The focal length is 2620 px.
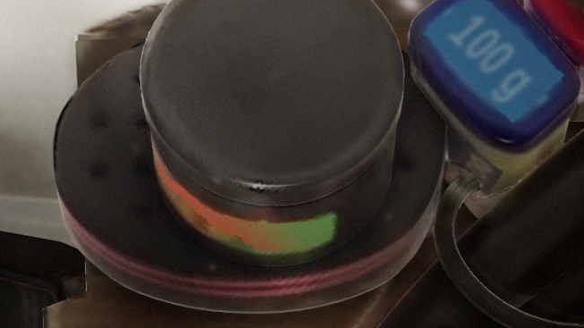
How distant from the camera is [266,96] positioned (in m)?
0.860

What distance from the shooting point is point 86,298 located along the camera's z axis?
95.6cm

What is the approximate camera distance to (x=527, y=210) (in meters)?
0.922

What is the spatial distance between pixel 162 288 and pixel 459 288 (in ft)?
0.353

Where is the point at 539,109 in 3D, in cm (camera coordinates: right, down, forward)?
(8.5, -1.9, 90.4)

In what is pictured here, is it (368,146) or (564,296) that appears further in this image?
(564,296)

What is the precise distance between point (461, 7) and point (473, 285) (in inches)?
3.89

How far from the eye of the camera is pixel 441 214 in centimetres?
91.5

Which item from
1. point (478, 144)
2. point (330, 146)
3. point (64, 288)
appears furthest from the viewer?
point (64, 288)

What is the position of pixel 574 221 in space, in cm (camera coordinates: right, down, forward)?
(9.9, 2.0, 91.9)

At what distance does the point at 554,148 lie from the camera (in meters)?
0.941

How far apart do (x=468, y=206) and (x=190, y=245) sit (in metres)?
0.114

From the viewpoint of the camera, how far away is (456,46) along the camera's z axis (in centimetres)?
91.4

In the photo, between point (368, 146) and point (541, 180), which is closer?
point (368, 146)

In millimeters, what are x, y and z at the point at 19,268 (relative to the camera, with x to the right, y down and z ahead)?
(-115, 44, 1102)

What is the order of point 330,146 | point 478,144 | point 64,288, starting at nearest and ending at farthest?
point 330,146 → point 478,144 → point 64,288

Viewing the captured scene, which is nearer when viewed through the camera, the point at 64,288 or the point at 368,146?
the point at 368,146

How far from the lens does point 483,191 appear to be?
944 millimetres

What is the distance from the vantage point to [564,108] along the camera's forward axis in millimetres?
907

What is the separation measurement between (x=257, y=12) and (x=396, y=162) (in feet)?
0.291

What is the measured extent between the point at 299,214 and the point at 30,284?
25.9 cm

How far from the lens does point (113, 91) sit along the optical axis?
939mm

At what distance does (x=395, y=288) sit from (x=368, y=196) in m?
0.076
